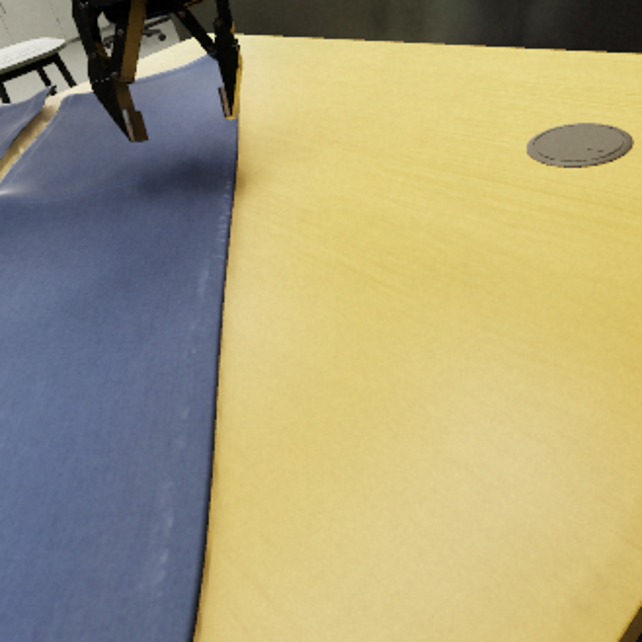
Q1. Which is farther from the spot the photo was taken from, the spot at pixel (x=61, y=178) or the white stool at (x=30, y=55)? Tell me briefly.
A1. The farther one is the white stool at (x=30, y=55).

Q2. How far from the white stool at (x=30, y=55) is the spot at pixel (x=385, y=539) in m? Tell me briefly.
A2. They're about 1.700 m apart.

Q3. Distance of the spot at pixel (x=172, y=486) relative to the spot at pixel (x=61, y=178) in m? Tell me briefly.
A3. Looks like 0.359 m.

Q4. What is the depth value of the spot at pixel (x=373, y=358) in m? Tell me briefly.
A4. It's 0.250 m away.

